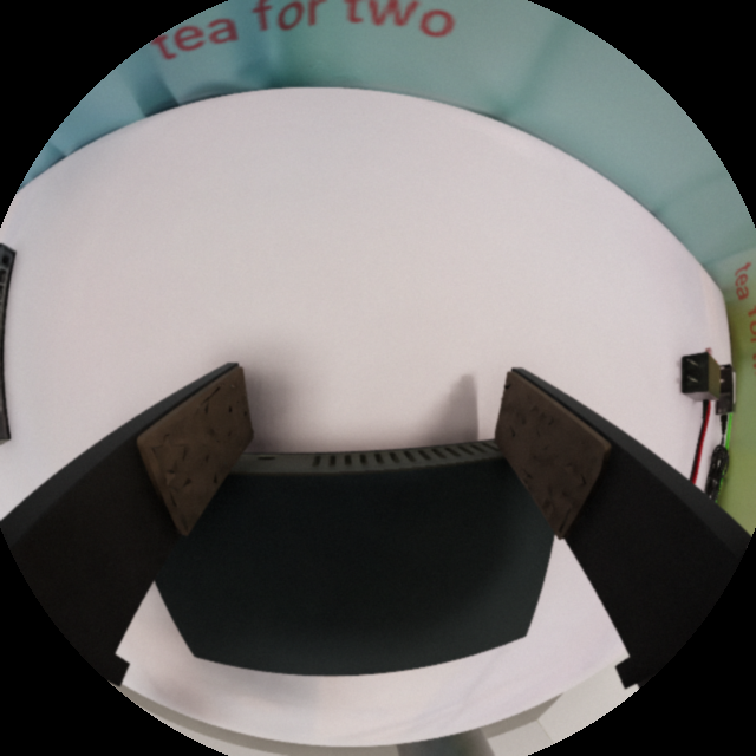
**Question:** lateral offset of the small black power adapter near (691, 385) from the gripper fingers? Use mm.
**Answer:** 240 millimetres right or so.

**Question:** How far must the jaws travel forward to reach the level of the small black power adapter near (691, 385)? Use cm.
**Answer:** It's 3.0 centimetres.

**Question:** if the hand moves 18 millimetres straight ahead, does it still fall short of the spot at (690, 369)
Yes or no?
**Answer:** Yes

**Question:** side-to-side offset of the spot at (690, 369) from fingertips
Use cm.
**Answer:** 24.1 centimetres right, roughly.

